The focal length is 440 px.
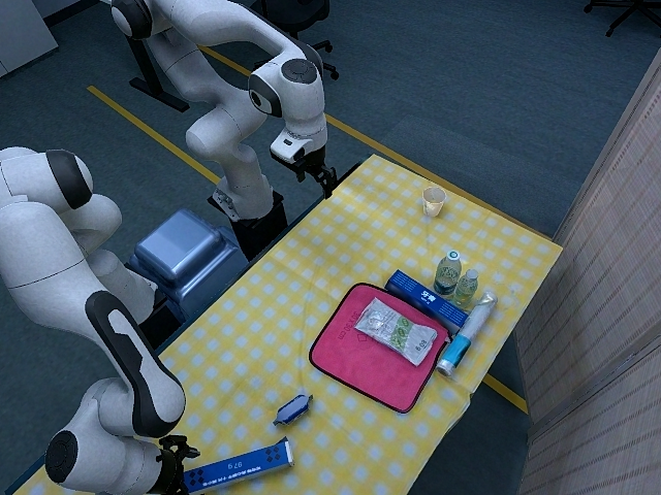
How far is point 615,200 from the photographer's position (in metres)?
1.13

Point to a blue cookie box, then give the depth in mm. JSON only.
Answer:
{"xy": [255, 466], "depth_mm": 992}

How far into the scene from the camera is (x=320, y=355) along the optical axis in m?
1.18

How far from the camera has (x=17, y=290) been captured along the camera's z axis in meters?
0.65

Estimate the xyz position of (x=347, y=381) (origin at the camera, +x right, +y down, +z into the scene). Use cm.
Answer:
(4.4, 34.2, 113.4)

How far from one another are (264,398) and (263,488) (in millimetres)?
203

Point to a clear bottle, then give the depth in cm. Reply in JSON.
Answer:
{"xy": [444, 269], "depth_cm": 114.5}

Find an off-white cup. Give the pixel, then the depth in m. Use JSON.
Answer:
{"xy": [436, 193], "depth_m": 1.425}

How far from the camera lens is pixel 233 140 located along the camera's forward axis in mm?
1213

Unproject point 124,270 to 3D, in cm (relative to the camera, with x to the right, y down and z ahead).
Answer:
(-54.4, 6.1, 117.3)

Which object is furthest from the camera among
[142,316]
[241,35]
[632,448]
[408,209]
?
[408,209]

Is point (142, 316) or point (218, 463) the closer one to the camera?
point (218, 463)

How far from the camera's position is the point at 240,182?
1.35 metres

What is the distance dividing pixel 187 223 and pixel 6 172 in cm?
77.0

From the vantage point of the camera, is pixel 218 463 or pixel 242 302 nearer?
pixel 218 463

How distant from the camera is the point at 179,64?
1.13m

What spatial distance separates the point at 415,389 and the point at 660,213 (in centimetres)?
67.1

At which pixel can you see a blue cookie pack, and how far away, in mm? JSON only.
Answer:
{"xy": [303, 401], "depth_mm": 1078}

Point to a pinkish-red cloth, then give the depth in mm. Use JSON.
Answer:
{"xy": [376, 360], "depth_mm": 1161}

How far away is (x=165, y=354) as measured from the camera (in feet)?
3.99

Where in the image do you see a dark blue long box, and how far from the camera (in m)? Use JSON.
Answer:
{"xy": [450, 318], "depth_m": 1.175}

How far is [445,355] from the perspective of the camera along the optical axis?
1124 millimetres

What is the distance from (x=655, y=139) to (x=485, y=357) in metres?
0.63
